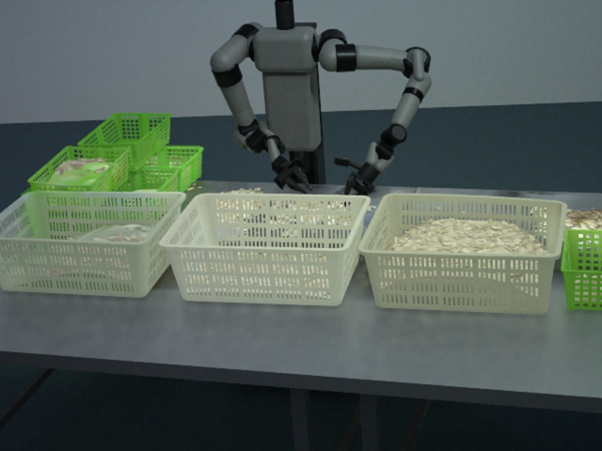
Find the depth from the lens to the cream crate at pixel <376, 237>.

Approx. 3.27 metres.

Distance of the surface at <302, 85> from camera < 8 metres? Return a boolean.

True

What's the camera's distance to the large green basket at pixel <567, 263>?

Approx. 3.18 metres.

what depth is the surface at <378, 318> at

Approx. 3.15 metres.

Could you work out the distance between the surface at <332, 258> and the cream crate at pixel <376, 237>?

Approx. 0.18 metres.

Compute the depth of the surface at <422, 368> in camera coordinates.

Approx. 2.90 metres.

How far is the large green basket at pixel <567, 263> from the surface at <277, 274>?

Approx. 0.76 metres.

